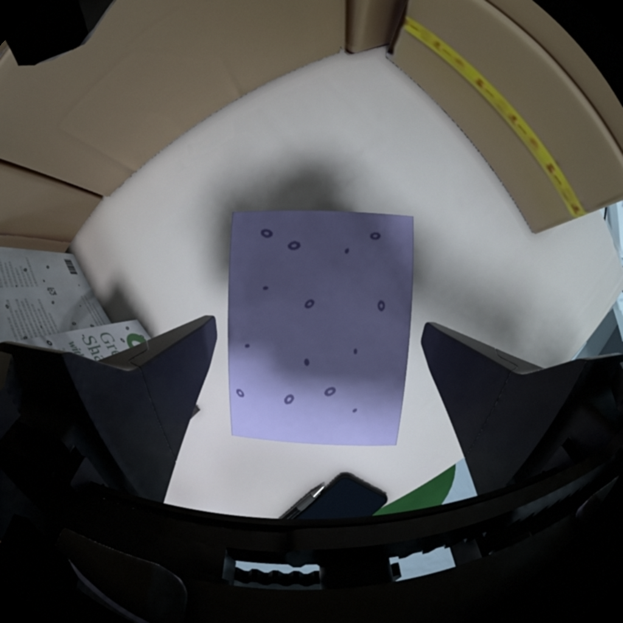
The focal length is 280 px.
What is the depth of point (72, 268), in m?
0.269
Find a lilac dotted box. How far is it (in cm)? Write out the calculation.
Location: (314, 344)
Endpoints: (227, 324), (409, 330)
Size in the image = √((409 - 227)² + (330 - 324)²) = 182 px
Actual size ≈ 8.3 cm
Depth = focal length × actual size / size in the image = 280 × 8.3 / 182 = 12.8 cm
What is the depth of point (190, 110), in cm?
23.2
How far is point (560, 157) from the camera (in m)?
0.152
